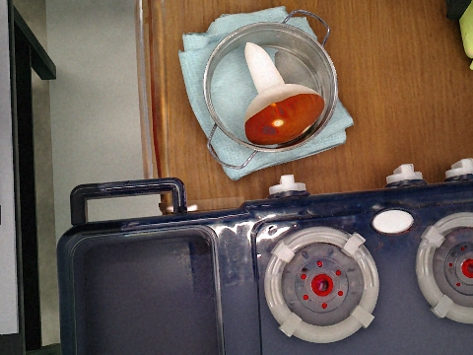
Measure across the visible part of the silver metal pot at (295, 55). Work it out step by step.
Physical size ≈ 10.1 cm
Edges: (206, 108), (334, 68)
Size in the image = √((334 - 206)² + (108 - 68)²) = 134 px
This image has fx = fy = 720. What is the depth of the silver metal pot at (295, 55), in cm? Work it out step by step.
Depth = focal length × physical size / size in the image = 720 × 10.1 / 134 = 54.3 cm
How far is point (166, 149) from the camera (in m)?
0.561
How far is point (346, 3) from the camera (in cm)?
60.1
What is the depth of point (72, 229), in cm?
50.4
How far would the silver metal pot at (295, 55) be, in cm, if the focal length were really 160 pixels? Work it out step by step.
Depth = focal length × physical size / size in the image = 160 × 10.1 / 134 = 12.1 cm
